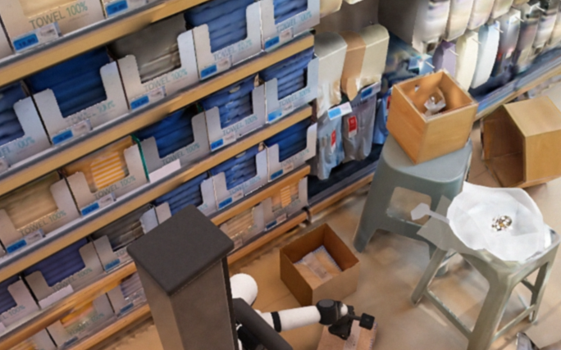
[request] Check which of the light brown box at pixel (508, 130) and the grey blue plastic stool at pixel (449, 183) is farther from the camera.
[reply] The light brown box, it's more distant.
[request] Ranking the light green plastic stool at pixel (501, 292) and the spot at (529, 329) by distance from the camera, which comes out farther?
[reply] The spot at (529, 329) lies farther out.
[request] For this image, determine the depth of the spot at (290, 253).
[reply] 2.25 m.
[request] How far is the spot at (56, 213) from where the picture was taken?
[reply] The depth is 1.62 m.
